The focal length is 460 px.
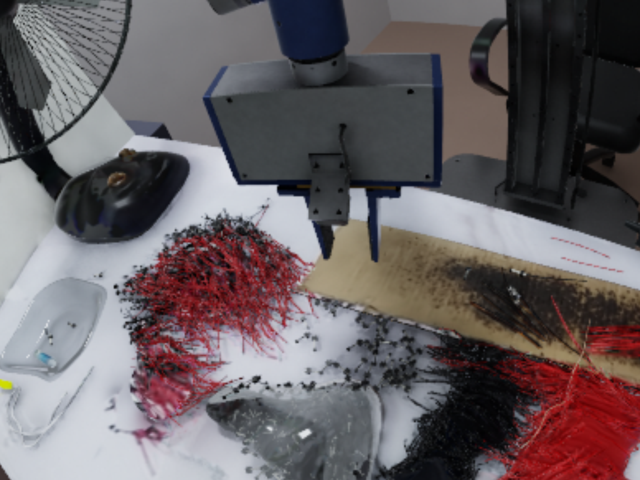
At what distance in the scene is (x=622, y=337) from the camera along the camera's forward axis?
37.4 centimetres

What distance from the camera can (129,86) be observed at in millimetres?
1324

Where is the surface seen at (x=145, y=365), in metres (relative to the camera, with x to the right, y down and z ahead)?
(-0.197, 0.142, 0.481)

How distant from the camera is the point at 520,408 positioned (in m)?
0.36

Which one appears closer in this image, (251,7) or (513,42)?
(513,42)

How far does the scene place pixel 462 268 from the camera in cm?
47.3

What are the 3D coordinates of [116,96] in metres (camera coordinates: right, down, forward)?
(-0.629, -0.459, 1.292)

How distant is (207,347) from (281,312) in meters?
0.09

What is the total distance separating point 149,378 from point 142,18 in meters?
1.25

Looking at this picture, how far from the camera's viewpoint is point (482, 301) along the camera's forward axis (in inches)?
17.39

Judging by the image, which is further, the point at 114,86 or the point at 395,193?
the point at 114,86

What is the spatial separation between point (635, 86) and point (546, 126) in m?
0.59

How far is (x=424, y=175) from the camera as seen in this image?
308mm

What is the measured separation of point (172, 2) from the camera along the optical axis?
1364 mm

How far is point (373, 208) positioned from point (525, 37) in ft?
1.98

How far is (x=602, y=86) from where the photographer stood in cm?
111.7

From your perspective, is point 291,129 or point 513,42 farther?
point 513,42
